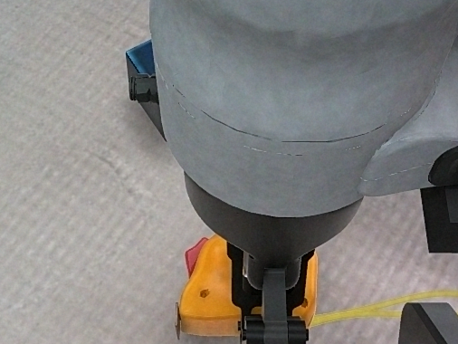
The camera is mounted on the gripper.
The surface at x=298, y=160 sits 0.083 meters from the gripper's fingertips.
The approach depth from the fingertips to the surface at x=247, y=234 is about 0.128 meters.
Before approaching the surface at x=422, y=38, the arm must first move 0.060 meters right and 0.050 meters up.
The horizontal offset in the image from the tool tip to the surface at x=247, y=234 is 0.024 meters right.
